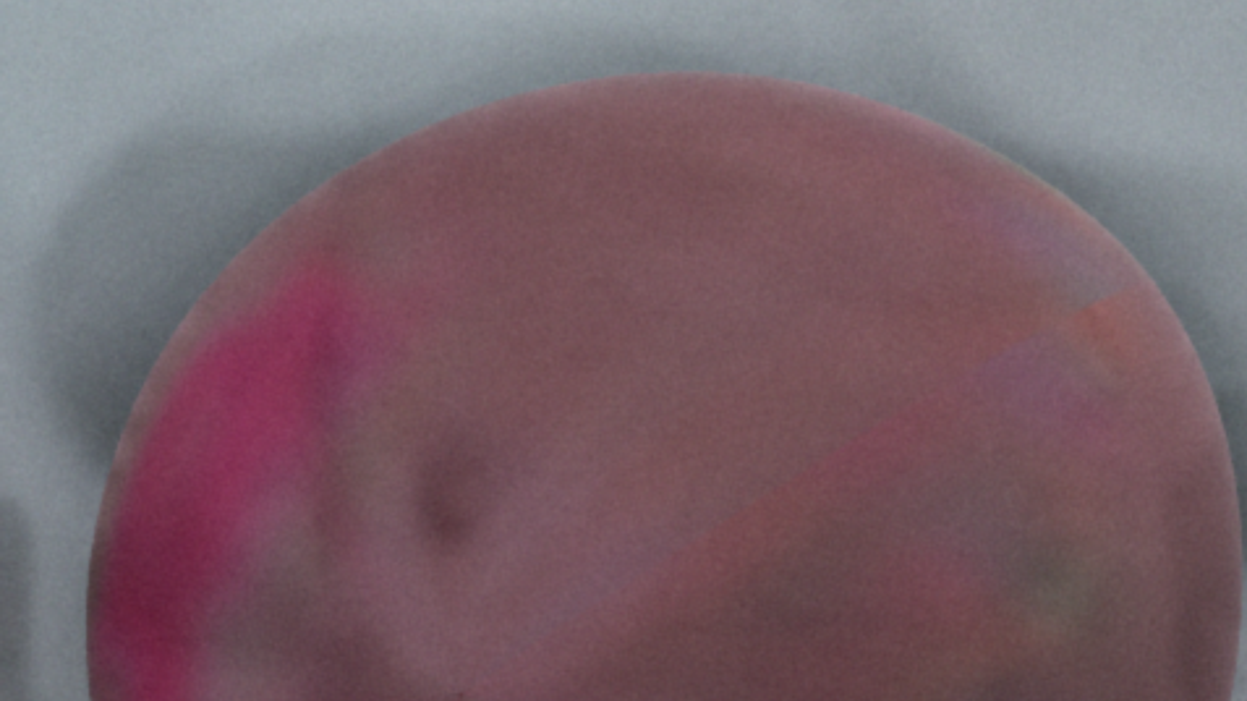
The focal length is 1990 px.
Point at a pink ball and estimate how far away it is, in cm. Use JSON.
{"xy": [722, 561], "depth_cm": 9.2}
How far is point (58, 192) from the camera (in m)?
0.143
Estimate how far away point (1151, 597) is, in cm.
10.4
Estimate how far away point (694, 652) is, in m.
0.091
